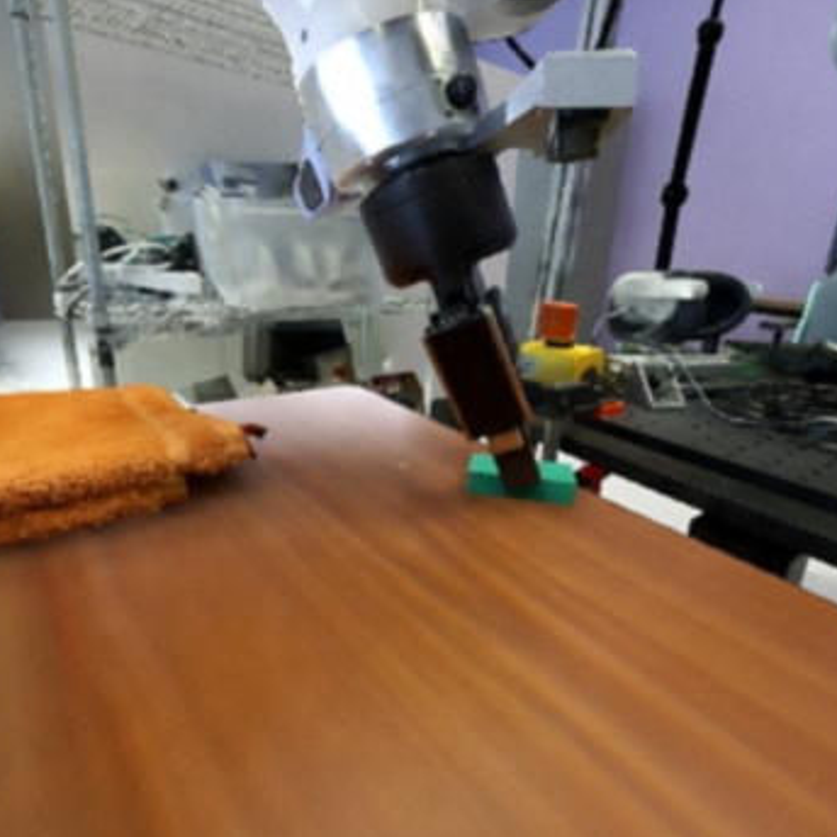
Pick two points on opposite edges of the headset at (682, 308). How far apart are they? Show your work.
Physical size ≈ 8.1 cm
Edges: (681, 342), (685, 270)
Size in pixels = sqrt((685 - 681)^2 + (342 - 270)^2) = 72 px
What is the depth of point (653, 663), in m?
0.192
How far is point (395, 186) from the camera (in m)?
0.249
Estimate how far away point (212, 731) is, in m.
0.155
